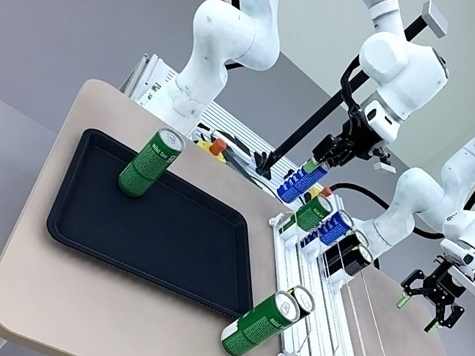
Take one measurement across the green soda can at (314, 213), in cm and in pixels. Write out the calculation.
True span ≈ 5.3 cm
Endpoints: (306, 203), (320, 221)
Span in the image = √((320 - 306)² + (221 - 203)²) = 23 px
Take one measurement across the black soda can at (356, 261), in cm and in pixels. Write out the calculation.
True span ≈ 5.2 cm
Endpoints: (350, 250), (362, 269)
Span in the image = √((362 - 350)² + (269 - 250)²) = 22 px
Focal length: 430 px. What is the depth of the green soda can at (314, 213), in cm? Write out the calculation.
Depth = focal length × true span / span in the image = 430 × 5.3 / 23 = 99.1 cm
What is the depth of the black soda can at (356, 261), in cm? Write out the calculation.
Depth = focal length × true span / span in the image = 430 × 5.2 / 22 = 101.6 cm
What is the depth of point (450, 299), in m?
1.042
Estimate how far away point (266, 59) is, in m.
1.114
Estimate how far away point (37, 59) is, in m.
2.298
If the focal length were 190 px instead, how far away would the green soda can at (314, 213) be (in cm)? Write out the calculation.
Depth = focal length × true span / span in the image = 190 × 5.3 / 23 = 43.8 cm
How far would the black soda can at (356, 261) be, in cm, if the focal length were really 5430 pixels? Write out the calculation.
Depth = focal length × true span / span in the image = 5430 × 5.2 / 22 = 1283.5 cm
